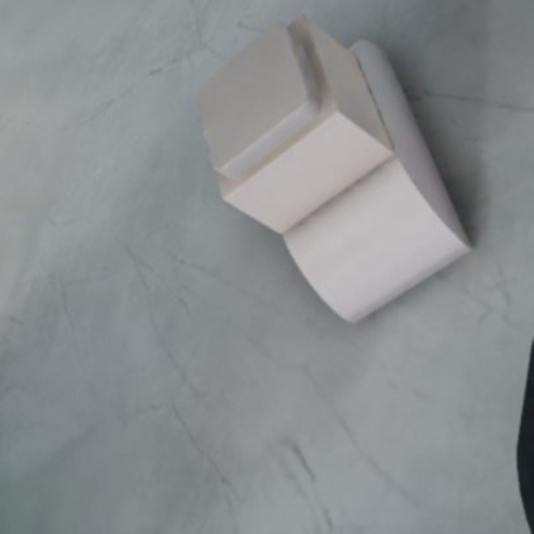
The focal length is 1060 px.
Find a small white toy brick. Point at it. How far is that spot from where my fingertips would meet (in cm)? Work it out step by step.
Where the fingertips would meet: pixel (190, 398), depth ≈ 7.9 cm
Small white toy brick: pixel (253, 118), depth ≈ 21.9 cm
Ahead = object depth − fingertip depth = 21.9 − 7.9 = 14.0 cm
Right of the fingertips ≈ 2.0 cm
Down from the fingertips ≈ -3.4 cm
Total distance = √(ahead² + right² + down²) = √(14.0² + 2.0² + (-3.4)²) = 14.5 cm
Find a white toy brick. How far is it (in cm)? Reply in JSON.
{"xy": [372, 221], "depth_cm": 22.2}
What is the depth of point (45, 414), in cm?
30.5
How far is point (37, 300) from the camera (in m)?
0.331
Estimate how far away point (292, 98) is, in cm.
21.3
